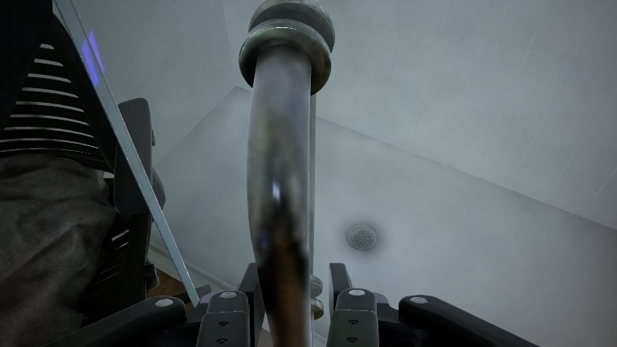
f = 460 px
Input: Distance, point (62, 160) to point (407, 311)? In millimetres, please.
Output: 866
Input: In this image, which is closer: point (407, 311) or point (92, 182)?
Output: point (407, 311)
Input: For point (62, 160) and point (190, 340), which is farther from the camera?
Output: point (62, 160)
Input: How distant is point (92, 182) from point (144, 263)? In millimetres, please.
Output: 189
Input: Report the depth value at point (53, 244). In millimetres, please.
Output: 764
